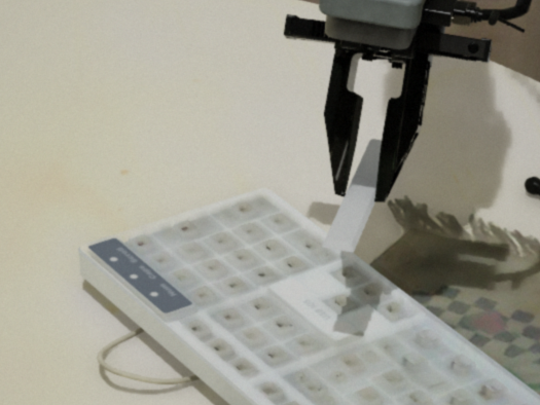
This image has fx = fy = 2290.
The direct distance between the white spacebar keycap located at 343,232 and the white keyboard cable located at 126,338 works out to 14 cm.
In camera coordinates, the white spacebar keycap located at 343,232 has a depth of 114 cm.
In this image, the depth of the point at 211,211 is roughly 127 cm.
The z-distance from the camera to the point at 201,334 is 117 cm.
The range from the camera to the white keyboard cable located at 126,338 is 120 cm.
The point at 226,316 has a depth from the camera of 119 cm.
The point at 395,45 sits 109 cm from the camera.
The camera sees the point at 348,288 at a depth of 122 cm.
